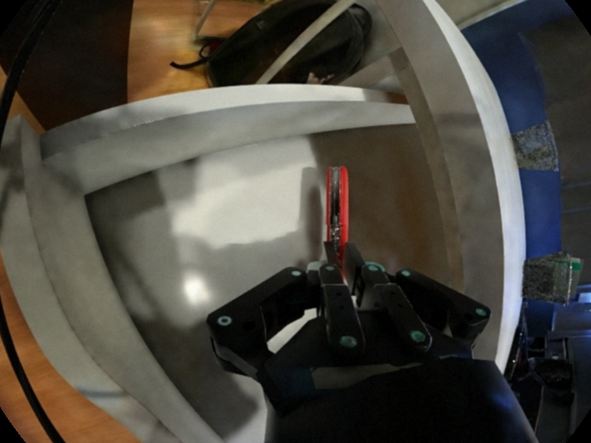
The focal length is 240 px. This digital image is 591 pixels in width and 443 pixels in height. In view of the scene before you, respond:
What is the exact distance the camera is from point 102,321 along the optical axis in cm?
6.9

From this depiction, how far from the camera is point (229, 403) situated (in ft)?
0.483

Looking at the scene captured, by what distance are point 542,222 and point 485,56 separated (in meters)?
0.580

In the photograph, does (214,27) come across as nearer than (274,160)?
No

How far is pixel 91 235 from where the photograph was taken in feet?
0.339

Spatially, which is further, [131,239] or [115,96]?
[115,96]

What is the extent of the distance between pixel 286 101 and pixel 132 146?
79 millimetres

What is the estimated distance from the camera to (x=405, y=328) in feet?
0.243

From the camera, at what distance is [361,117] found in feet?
0.683

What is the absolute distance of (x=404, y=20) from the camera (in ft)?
0.350

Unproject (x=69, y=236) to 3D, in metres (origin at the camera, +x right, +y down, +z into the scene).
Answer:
(-0.091, 0.006, 0.067)

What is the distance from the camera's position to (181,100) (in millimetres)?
83

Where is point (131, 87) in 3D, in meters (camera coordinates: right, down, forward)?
(-0.545, -0.446, 0.579)

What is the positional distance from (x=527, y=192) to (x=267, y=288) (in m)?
0.897

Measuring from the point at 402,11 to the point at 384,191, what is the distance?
0.202 meters

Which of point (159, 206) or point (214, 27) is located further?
point (214, 27)

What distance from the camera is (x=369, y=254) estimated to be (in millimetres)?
248

